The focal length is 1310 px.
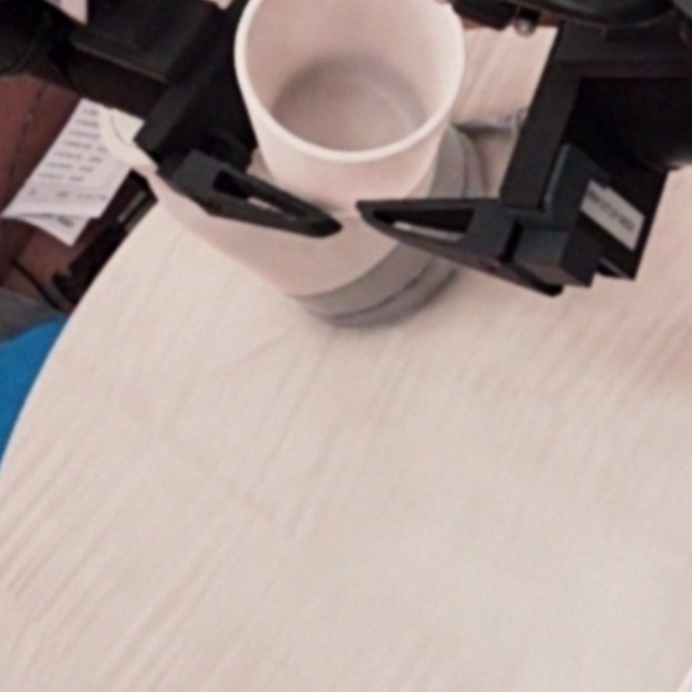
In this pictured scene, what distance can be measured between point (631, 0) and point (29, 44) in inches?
13.77

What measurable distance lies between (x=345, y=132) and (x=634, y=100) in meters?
0.20

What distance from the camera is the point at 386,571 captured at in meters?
0.70

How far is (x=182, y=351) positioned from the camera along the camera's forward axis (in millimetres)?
862

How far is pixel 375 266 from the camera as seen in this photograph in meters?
0.72

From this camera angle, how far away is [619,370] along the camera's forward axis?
662 millimetres

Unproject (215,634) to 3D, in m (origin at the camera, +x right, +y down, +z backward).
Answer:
(-0.071, 0.156, -0.755)

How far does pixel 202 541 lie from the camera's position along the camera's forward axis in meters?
0.79

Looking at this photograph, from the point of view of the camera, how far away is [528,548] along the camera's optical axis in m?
0.66

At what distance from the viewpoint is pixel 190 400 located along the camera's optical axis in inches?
33.07

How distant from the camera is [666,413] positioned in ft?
2.09

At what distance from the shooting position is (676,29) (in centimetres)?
30.0

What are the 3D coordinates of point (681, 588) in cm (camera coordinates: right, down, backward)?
(15.0, 10.6, -60.3)

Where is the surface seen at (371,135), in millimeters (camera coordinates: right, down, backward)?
(10, -83, -514)
